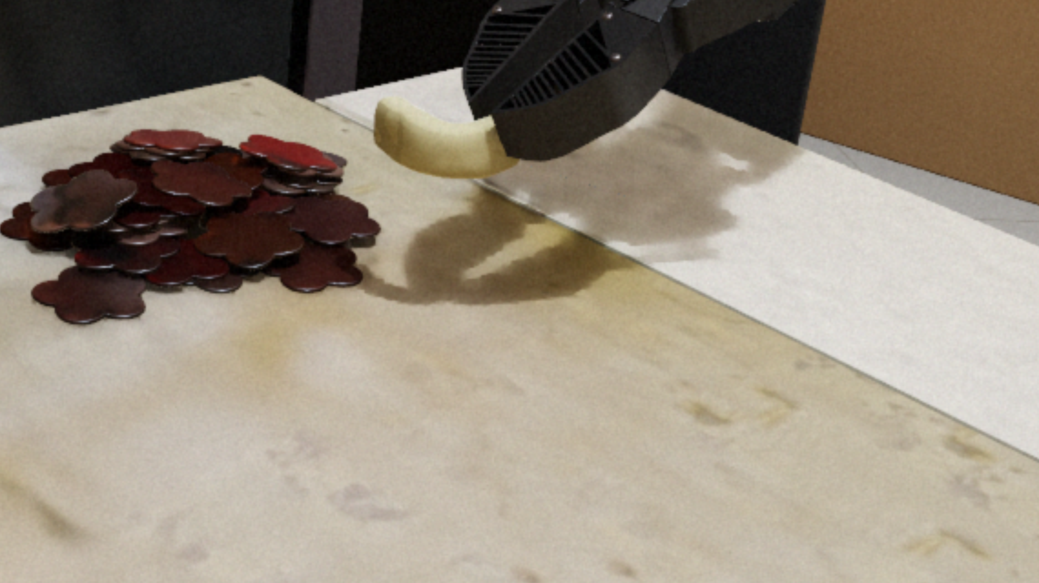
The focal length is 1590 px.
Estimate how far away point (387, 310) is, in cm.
58.1
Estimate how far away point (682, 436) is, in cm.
52.1
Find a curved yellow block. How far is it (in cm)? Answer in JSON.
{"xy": [476, 152], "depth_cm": 55.2}
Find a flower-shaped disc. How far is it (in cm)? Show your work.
Pixel: (90, 199)
Edge pixels: (29, 205), (134, 196)
Span in pixels = sqrt((134 - 29)^2 + (205 - 196)^2) = 105 px
Real span: about 4.2 cm
Depth = focal length * real span / span in pixels = 1590 * 4.2 / 105 = 63.6 cm
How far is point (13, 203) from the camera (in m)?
0.632
